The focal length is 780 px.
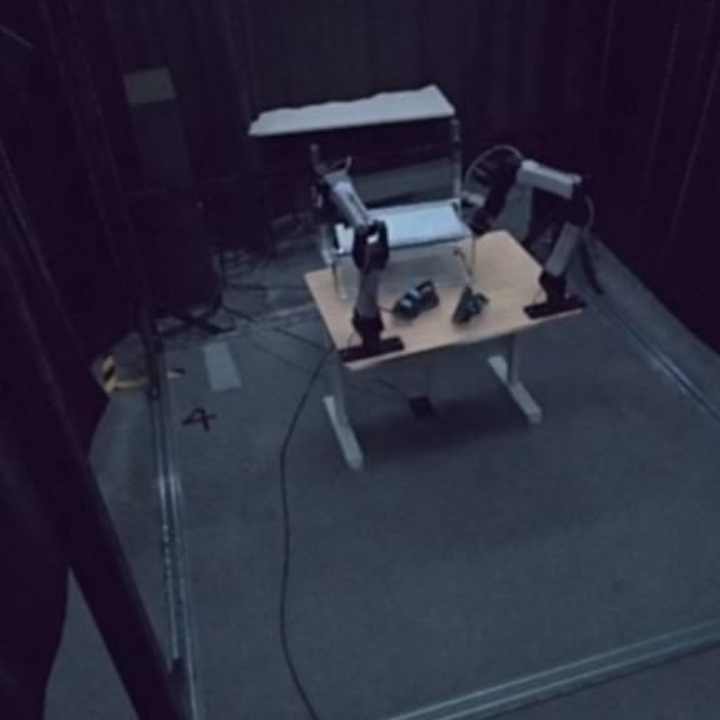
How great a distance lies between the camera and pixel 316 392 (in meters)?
3.306

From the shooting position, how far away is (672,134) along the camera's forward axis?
3.419m

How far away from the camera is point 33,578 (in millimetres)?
2384

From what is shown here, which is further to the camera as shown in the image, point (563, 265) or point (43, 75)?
point (43, 75)

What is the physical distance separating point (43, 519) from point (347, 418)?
3.893 ft

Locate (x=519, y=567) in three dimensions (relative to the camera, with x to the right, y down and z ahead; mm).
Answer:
(511, 665, 2529)

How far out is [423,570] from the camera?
254.3cm

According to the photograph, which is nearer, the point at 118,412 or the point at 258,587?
the point at 258,587

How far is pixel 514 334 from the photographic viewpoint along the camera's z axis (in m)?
3.032

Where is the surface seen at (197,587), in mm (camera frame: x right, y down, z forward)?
(-531, 740, 2549)

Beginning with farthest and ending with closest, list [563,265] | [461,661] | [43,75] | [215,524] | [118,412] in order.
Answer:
[118,412], [43,75], [215,524], [563,265], [461,661]

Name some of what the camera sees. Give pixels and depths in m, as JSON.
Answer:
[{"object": "black sandal", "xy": [421, 304], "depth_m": 2.587}]

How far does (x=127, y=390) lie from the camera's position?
340.4 cm

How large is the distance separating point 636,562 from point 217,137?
2796 millimetres

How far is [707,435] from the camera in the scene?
2947mm

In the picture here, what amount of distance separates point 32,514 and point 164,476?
21.02 inches

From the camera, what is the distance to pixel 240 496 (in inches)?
112.52

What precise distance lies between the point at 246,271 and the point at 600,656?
103.87 inches
